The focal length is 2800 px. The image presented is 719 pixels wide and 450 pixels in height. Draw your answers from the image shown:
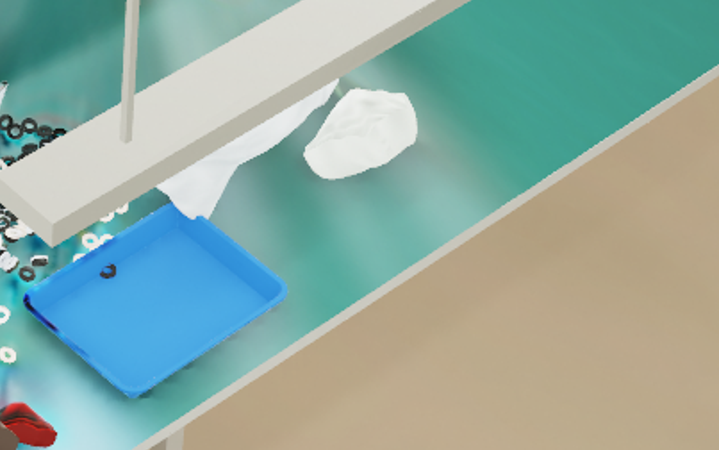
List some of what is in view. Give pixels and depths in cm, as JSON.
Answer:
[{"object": "blue tray", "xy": [206, 274], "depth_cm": 429.7}]

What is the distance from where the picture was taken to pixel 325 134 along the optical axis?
4474 mm

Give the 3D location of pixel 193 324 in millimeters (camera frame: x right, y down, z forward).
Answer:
(-251, 150, 4222)

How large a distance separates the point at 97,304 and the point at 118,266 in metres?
0.09

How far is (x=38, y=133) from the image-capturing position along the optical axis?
14.652ft

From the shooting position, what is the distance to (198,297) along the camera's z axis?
426.1cm

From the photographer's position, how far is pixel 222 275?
4.30 m

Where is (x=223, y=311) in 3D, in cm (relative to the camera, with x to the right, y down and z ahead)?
(-20.6, 13.1, 424.6)

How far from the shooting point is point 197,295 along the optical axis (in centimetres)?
426.4

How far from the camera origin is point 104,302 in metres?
4.24

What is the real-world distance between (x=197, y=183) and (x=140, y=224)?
0.357 ft

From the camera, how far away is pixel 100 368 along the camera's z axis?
13.421 feet

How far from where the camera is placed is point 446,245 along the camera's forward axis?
14.455 feet

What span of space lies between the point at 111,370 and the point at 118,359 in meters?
0.02

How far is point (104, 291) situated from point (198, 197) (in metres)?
0.21
